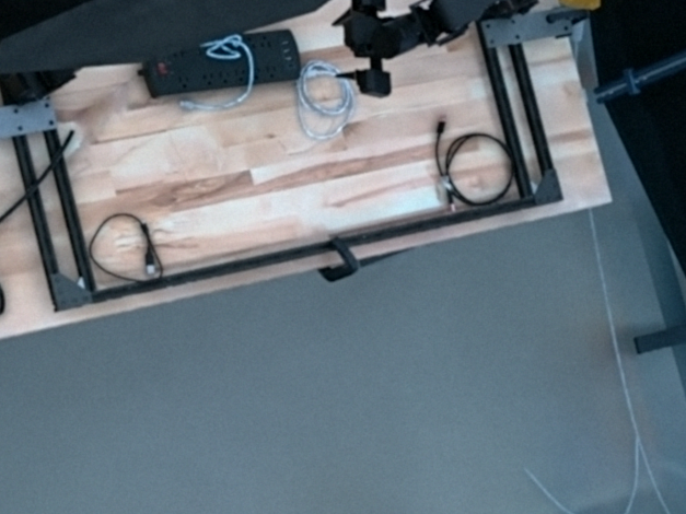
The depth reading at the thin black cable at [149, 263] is 4.0 meters.
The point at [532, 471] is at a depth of 5.2 meters.
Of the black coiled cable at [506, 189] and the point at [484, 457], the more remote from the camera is the point at [484, 457].
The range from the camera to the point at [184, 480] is 4.9 meters.
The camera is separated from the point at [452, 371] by 5.2 meters.
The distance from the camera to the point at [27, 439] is 4.7 meters.
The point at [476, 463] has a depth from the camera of 5.2 meters.
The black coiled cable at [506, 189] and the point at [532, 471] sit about 1.1 meters from each other.
